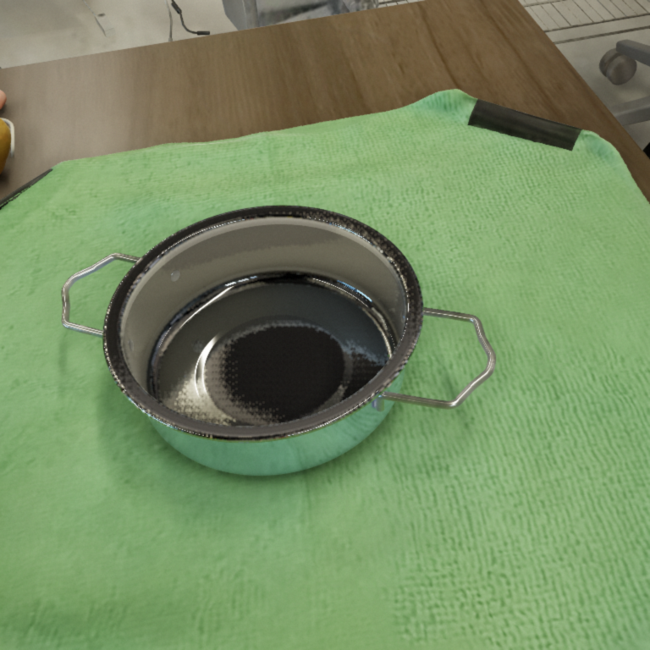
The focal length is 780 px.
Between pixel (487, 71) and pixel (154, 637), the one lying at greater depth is pixel (487, 71).
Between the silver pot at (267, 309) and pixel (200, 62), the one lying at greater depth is pixel (200, 62).
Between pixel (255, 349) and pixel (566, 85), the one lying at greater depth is pixel (566, 85).
